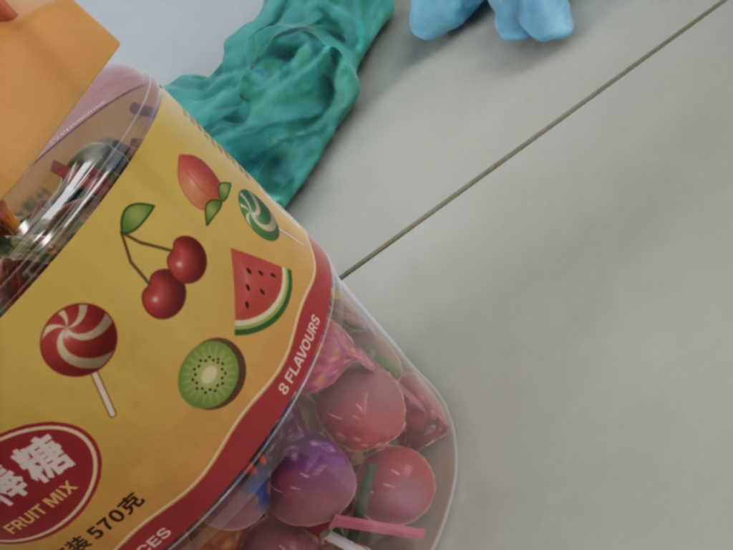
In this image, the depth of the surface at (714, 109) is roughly 356 millimetres.
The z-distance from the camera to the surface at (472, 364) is 349 millimetres.
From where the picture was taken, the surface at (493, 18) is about 570 millimetres away.
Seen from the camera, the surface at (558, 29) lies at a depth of 466 millimetres.
